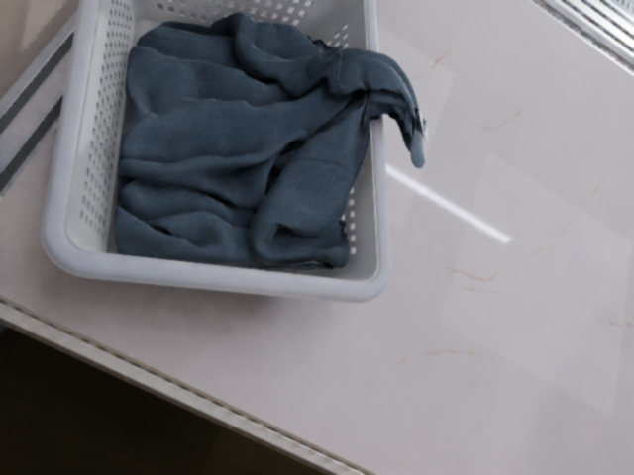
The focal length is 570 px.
- what's the real distance the spot at pixel (482, 85) to the spot at pixel (585, 251)
a) 469 mm
b) 247 mm
c) 891 mm
- b
- How far from the camera would you say the spot at pixel (360, 126) is?
a) 479 mm
b) 896 mm
- a
- What's the z-distance of the spot at pixel (607, 253) from the camera?
a) 726 mm
b) 1554 mm
- a
- What's the depth of the spot at pixel (515, 181) in this frame?
a) 705 mm
b) 1422 mm
- a
